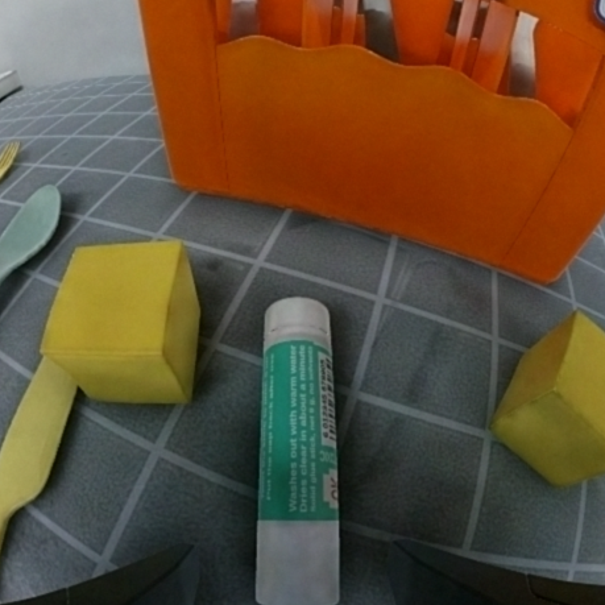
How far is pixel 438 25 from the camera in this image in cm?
11.6

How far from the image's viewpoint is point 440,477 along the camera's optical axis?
0.090 m

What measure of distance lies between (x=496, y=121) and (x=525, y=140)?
12 millimetres

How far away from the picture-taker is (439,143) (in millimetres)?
105

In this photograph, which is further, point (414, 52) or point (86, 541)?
point (414, 52)

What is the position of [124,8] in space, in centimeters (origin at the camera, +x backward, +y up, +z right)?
(-22.9, 29.4, -16.5)

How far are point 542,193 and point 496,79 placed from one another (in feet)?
0.144

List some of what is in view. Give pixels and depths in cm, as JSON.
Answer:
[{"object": "green spoon", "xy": [45, 202], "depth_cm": 14.0}, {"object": "yellow knife", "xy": [41, 406], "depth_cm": 8.7}, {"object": "yellow cube", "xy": [136, 328], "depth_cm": 7.5}]

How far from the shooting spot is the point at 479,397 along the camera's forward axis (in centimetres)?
10.6

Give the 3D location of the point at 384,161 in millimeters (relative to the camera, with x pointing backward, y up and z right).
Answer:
(-118, 51, 30)

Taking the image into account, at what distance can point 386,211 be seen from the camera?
135 mm

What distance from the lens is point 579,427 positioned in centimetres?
6.8

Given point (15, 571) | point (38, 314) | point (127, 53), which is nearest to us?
point (15, 571)

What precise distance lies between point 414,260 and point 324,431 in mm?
87

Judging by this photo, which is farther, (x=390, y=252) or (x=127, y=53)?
(x=127, y=53)

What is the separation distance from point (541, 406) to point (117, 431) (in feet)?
0.398

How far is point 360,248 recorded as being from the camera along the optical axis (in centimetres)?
14.2

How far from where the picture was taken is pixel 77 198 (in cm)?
15.7
